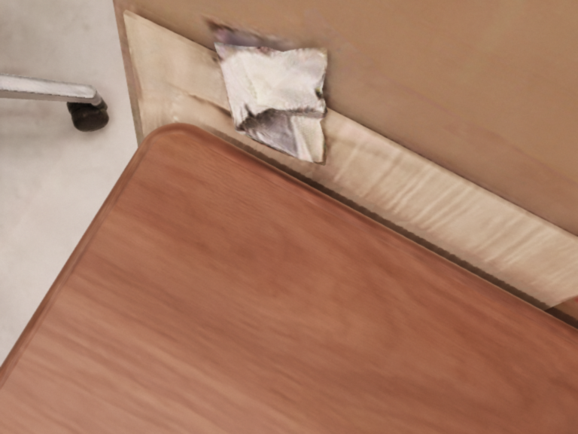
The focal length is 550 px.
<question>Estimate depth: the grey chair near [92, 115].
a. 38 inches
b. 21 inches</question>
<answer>a.</answer>
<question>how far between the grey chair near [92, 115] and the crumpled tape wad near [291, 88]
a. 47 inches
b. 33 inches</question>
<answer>b.</answer>
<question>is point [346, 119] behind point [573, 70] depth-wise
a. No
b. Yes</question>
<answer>b.</answer>
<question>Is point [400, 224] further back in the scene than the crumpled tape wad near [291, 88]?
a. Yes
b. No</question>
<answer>a.</answer>
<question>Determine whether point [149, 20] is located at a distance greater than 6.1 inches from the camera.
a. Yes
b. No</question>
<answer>a.</answer>
